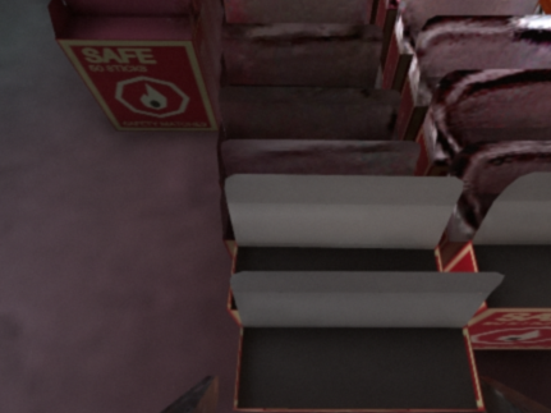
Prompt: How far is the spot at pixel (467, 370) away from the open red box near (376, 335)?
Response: About 0.9 inches apart.

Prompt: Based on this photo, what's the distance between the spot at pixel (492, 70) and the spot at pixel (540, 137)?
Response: About 1.6 inches, straight-line.

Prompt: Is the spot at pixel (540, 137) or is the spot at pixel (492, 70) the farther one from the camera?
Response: I'd go with the spot at pixel (540, 137).

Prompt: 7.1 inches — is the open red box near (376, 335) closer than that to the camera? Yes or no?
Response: yes

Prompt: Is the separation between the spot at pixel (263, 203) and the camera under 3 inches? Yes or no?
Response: no

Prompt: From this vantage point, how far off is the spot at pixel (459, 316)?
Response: The camera is 3.8 inches from the spot at pixel (459, 316).

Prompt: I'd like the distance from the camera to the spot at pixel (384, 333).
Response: I'd say 4.1 inches.

